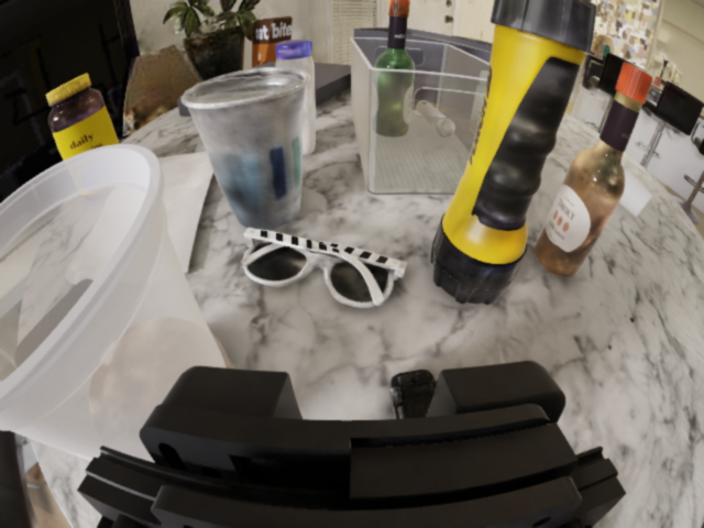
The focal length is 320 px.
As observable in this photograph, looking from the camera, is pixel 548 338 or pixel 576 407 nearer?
pixel 576 407

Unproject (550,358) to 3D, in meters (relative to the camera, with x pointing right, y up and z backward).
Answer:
(0.138, -0.065, -0.183)

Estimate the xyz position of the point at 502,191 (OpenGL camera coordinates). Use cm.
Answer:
(8.2, 3.9, -15.6)

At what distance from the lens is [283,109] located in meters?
0.190

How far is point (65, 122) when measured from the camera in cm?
22.8

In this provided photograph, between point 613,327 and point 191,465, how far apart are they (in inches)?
11.43

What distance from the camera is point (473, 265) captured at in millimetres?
186

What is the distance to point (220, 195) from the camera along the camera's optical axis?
1.006 feet

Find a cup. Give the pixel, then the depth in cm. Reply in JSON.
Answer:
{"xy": [254, 179], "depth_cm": 22.0}

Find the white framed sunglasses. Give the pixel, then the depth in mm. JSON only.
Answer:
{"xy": [358, 281], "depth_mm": 225}

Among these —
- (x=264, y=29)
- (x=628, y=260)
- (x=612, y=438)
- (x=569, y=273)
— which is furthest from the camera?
(x=264, y=29)

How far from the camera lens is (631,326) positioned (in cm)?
19.5

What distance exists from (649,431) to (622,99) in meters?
0.233

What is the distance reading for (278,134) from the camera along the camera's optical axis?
0.665 feet

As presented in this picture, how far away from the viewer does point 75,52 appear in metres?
0.436

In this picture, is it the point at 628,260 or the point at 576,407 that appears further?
the point at 628,260

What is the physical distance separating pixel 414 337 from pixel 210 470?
0.173m

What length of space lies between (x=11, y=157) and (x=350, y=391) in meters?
0.947

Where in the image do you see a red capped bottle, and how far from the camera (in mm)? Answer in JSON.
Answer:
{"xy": [561, 255], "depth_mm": 219}

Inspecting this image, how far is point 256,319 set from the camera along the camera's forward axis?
0.206m
